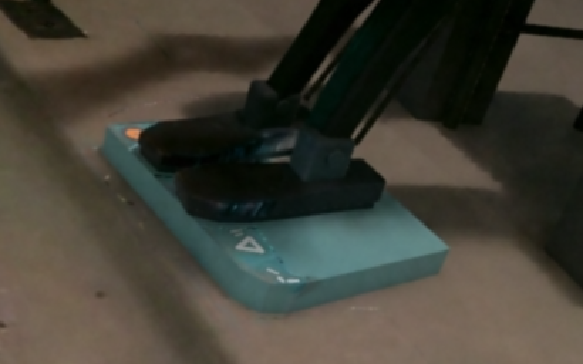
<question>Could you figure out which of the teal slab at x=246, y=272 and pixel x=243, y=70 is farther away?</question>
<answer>Pixel x=243, y=70</answer>
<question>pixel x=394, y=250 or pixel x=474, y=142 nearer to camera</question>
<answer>Pixel x=394, y=250</answer>
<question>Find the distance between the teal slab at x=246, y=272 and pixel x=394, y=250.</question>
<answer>19.8cm</answer>
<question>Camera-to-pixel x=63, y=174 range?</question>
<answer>95.0cm</answer>
